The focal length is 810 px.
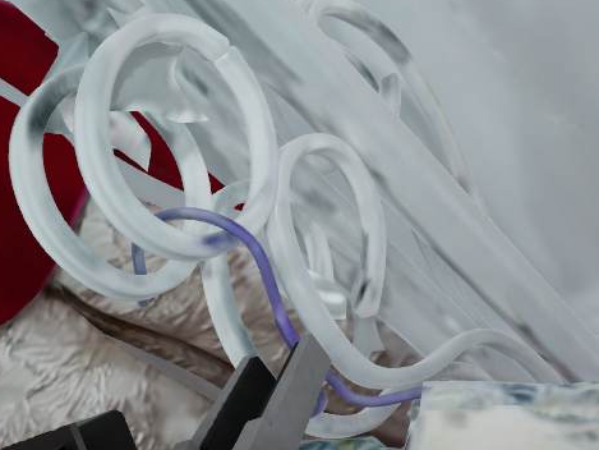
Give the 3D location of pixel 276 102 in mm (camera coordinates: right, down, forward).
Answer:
(-11, -59, 398)

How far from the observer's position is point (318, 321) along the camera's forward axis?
0.999ft

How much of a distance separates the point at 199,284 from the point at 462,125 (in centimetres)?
24.4

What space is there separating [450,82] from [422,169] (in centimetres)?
24.3

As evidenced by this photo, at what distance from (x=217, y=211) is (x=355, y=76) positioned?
3.56 inches

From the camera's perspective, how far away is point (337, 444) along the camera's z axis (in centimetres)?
37.5

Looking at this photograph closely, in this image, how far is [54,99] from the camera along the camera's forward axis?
0.962 ft

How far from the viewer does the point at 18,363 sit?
58.9 centimetres

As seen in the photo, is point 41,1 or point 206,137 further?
point 206,137

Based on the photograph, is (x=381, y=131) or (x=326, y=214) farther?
(x=326, y=214)

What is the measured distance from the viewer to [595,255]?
2.463 feet

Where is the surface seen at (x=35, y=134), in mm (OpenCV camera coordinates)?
(-88, -30, 281)

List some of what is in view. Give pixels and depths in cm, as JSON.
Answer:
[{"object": "white rack", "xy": [336, 101], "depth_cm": 35.6}, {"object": "purple hanger", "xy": [189, 212], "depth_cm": 27.7}]

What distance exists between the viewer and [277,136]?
0.39 m

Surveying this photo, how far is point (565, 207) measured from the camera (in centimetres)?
70.2

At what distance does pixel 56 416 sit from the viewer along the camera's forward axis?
597 mm

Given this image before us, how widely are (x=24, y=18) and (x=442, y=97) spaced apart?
1.046 feet
